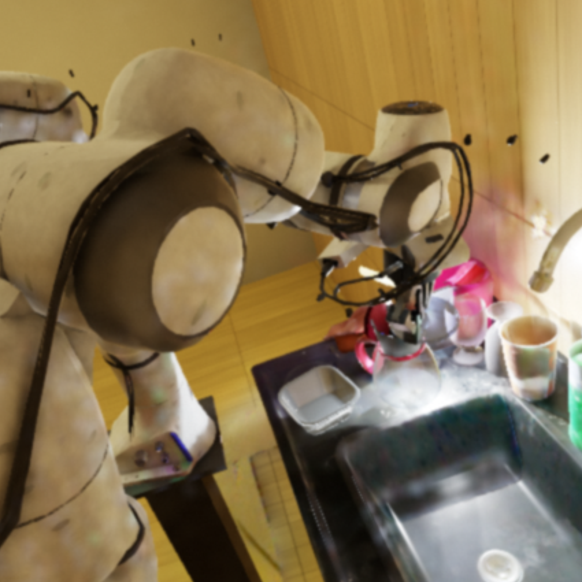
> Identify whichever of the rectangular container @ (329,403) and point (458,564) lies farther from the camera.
the rectangular container @ (329,403)
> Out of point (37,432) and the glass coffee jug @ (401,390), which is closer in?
point (37,432)
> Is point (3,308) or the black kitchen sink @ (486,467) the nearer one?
point (3,308)
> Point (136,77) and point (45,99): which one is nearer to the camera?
point (136,77)
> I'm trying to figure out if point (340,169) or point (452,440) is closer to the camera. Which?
point (340,169)
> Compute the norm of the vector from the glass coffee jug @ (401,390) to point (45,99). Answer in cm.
roughly 75.0 cm
